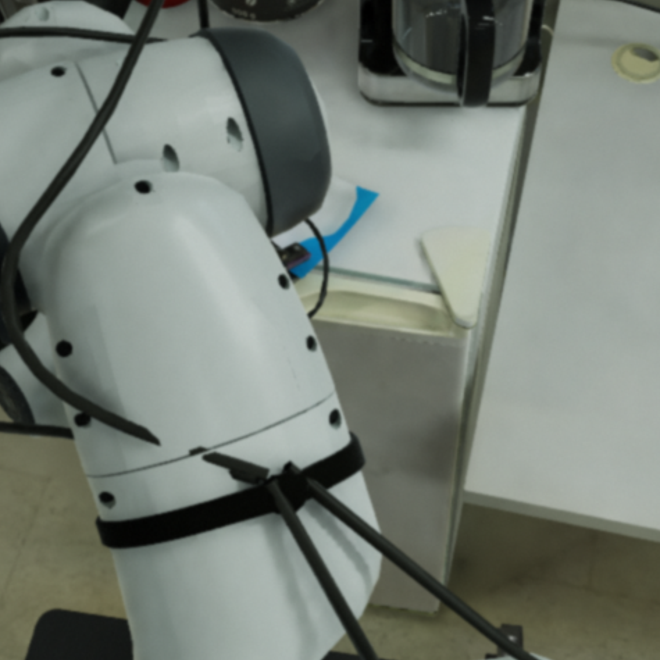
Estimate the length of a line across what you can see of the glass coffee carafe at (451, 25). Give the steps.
True size ≈ 14.3 cm
Opposite edges: (391, 25), (529, 25)
Size in pixels = 529 − 391 = 138 px
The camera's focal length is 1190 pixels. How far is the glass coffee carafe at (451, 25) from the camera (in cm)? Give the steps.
Distance from the camera = focal length × true size / size in pixels = 1190 × 14.3 / 138 = 123.3 cm
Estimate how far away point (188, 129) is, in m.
0.533
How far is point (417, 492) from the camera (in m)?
1.515
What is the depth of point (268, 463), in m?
0.460
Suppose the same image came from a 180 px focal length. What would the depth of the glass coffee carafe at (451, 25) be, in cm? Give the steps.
Distance from the camera = focal length × true size / size in pixels = 180 × 14.3 / 138 = 18.7 cm
